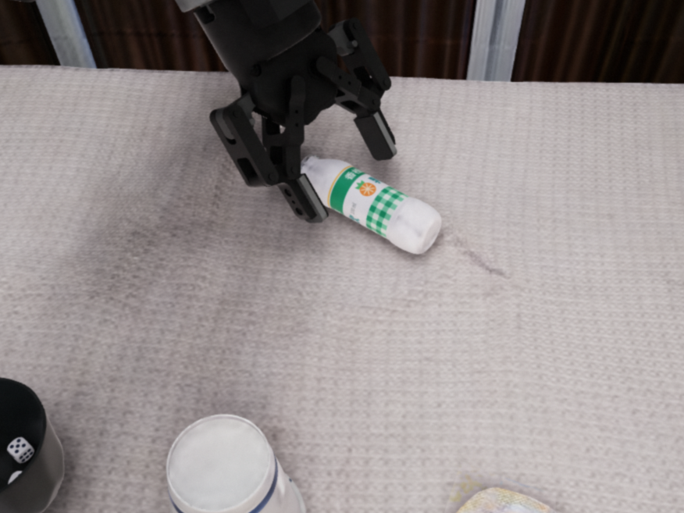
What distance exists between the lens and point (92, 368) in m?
0.52

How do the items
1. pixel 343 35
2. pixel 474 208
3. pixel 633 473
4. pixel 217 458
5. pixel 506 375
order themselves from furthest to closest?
pixel 474 208, pixel 343 35, pixel 506 375, pixel 633 473, pixel 217 458

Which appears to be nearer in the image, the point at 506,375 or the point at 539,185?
the point at 506,375

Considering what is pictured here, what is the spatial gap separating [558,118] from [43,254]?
0.44 m

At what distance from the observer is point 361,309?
21.65 inches

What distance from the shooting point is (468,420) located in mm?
496

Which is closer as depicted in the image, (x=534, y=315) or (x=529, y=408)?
(x=529, y=408)

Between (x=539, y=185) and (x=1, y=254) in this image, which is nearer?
(x=1, y=254)

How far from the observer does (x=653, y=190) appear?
2.048 ft

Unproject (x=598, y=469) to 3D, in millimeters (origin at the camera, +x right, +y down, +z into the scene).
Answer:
(157, 131, 475)

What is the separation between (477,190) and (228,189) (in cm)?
20.1

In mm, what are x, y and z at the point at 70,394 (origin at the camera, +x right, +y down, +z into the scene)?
(-177, 90, 511)

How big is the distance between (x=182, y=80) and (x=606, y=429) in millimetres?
474

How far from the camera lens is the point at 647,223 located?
60.1 centimetres

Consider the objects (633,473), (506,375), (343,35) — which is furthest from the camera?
(343,35)

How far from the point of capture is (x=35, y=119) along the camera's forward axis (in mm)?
686

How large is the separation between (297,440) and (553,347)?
0.19 m

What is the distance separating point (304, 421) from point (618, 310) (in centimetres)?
23.6

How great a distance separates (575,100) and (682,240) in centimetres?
17.3

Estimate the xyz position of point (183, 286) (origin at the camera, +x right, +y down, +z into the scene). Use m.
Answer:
(-0.115, 0.022, 0.565)

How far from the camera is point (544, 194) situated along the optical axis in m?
0.62

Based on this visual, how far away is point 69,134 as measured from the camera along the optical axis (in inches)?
26.50

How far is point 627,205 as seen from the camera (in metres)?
0.61
